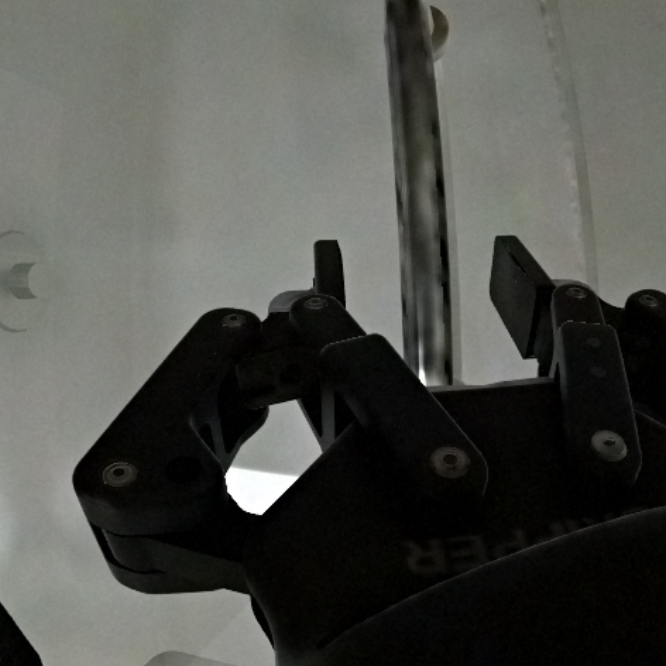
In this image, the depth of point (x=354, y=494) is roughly 3 in.
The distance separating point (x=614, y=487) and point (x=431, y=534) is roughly 1 in.
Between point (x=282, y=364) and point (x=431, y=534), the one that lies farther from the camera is point (x=282, y=364).
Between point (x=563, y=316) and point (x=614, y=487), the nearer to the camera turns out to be point (x=614, y=487).
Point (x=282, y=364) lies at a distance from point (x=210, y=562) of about 2 in.
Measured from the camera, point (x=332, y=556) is 3 in away.
